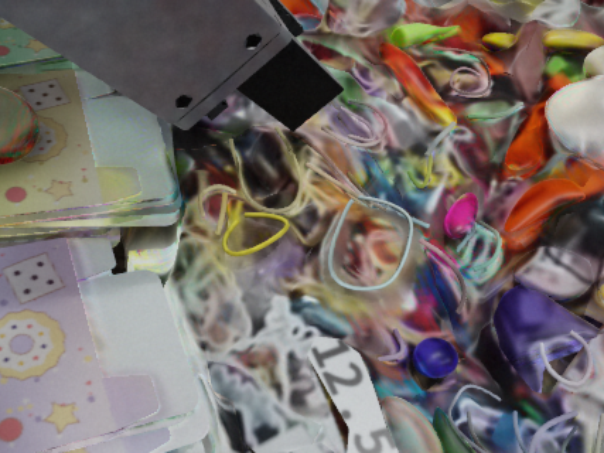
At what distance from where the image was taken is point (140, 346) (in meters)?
0.283

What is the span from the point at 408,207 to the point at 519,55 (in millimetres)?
121

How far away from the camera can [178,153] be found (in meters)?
0.351

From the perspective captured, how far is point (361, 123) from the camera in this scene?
0.393m

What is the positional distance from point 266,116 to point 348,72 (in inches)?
1.99

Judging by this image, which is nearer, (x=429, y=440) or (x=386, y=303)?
(x=429, y=440)

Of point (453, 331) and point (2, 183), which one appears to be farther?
point (453, 331)

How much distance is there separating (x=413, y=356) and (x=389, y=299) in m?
0.027

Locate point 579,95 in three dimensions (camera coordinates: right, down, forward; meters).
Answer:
(0.136, -0.064, 0.376)

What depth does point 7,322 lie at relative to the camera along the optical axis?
10.81 inches

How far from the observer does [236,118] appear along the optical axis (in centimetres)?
36.8

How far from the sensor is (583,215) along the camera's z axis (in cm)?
36.6

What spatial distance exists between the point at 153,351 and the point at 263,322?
0.054 metres

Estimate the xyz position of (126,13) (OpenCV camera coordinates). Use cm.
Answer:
(-4.3, -5.3, 18.8)

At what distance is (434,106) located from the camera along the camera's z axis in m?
0.397

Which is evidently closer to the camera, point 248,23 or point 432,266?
point 248,23

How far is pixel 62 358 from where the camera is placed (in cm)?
27.1
